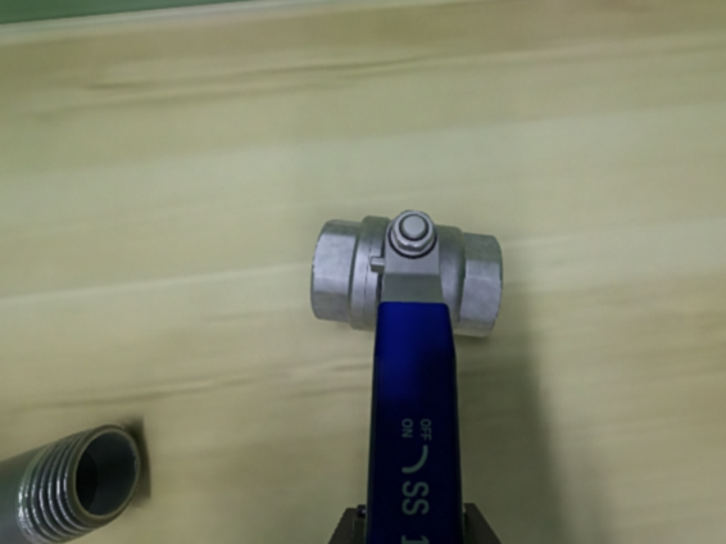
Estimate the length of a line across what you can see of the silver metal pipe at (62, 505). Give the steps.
Actual size ≈ 3.2 cm
Endpoints: (41, 446), (74, 538)
Apparent size = √((74 − 41)² + (538 − 446)²) = 98 px
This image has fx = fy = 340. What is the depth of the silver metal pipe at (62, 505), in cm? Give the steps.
Distance = focal length × actual size ÷ apparent size = 340 × 3.2 ÷ 98 = 11.1 cm
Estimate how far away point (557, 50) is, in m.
0.184
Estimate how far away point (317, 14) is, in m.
0.191
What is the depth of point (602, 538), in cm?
12.7
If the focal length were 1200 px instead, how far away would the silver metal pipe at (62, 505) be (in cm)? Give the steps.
Distance = focal length × actual size ÷ apparent size = 1200 × 3.2 ÷ 98 = 39.2 cm
